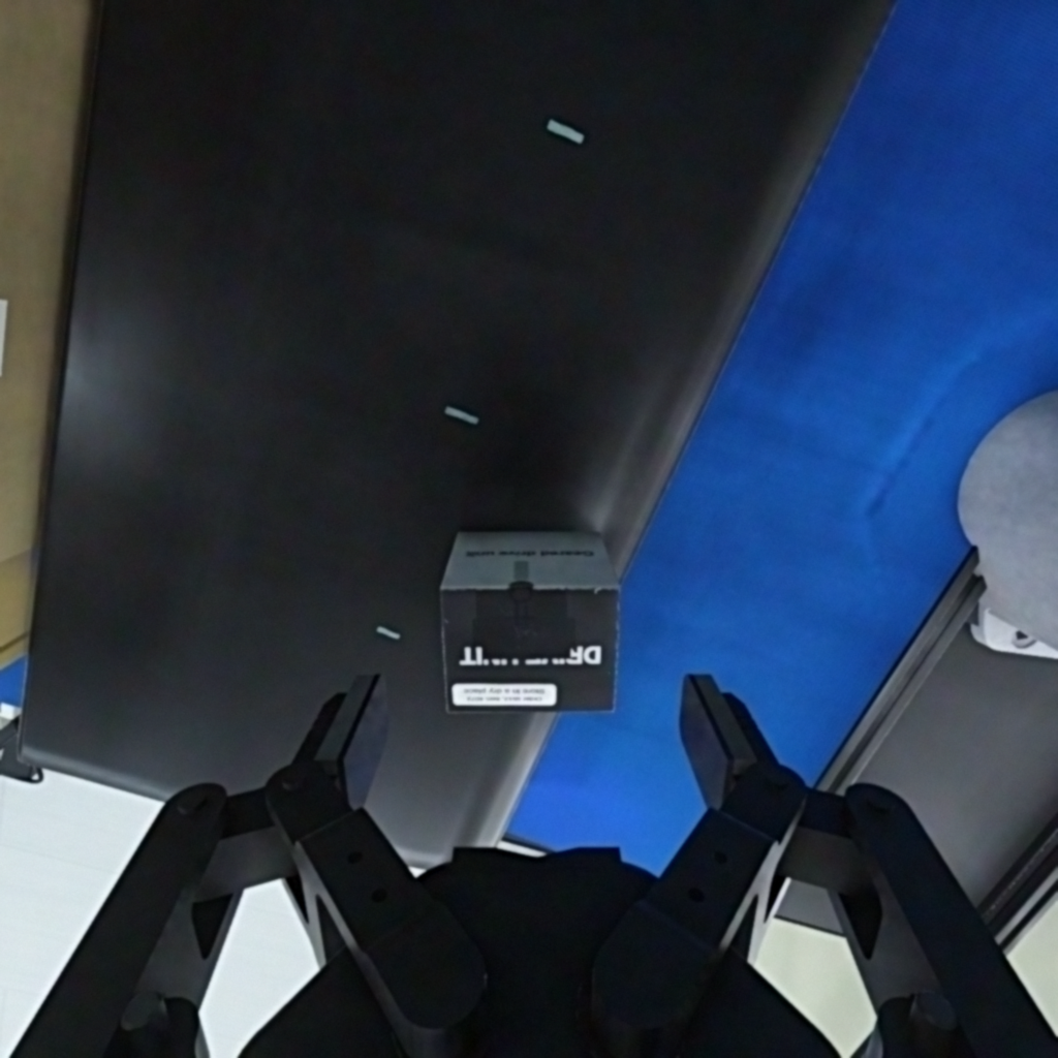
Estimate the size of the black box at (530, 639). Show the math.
True size ≈ 6.8 cm
Opposite edges: (530, 532), (531, 712)
Size in pixels = √((531 − 530)² + (712 − 532)²) = 180 px
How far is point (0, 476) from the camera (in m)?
0.205
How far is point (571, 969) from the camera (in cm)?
8.5
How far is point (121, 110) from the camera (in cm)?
18.4
